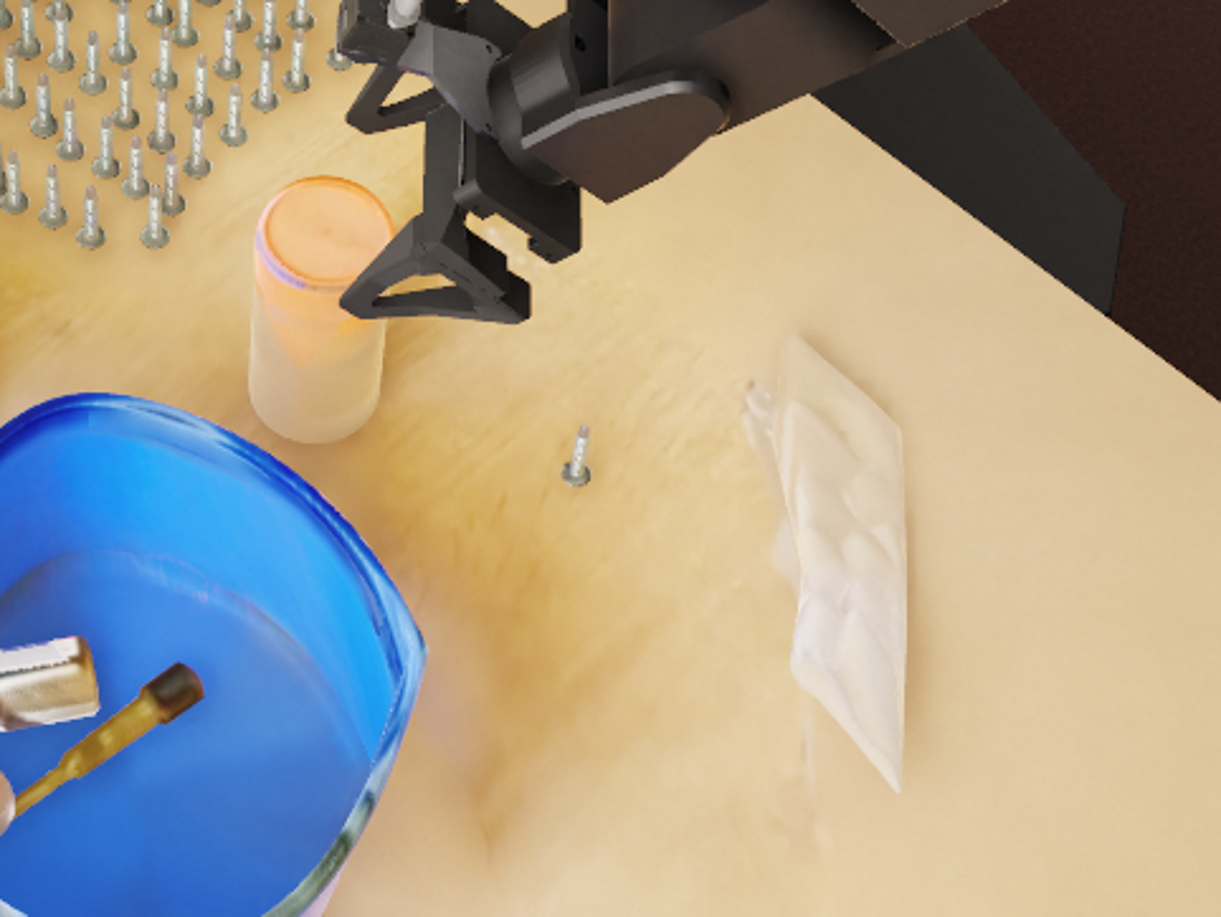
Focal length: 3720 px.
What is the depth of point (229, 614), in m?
1.600
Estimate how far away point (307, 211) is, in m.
1.580
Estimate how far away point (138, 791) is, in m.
1.549
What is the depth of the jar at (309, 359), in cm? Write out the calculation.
Physical size ≈ 5.8 cm
Endpoints: (250, 354), (381, 367)
Size in the image = √((381 - 250)² + (367 - 354)²) = 132 px
Depth = focal length · physical size / size in the image = 3720 · 5.8 / 132 = 163.5 cm
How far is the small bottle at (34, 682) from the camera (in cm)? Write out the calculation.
Physical size ≈ 3.3 cm
Endpoints: (28, 646), (43, 724)
Size in the image = √((43 - 28)² + (724 - 646)²) = 79 px
Depth = focal length · physical size / size in the image = 3720 · 3.3 / 79 = 155.4 cm
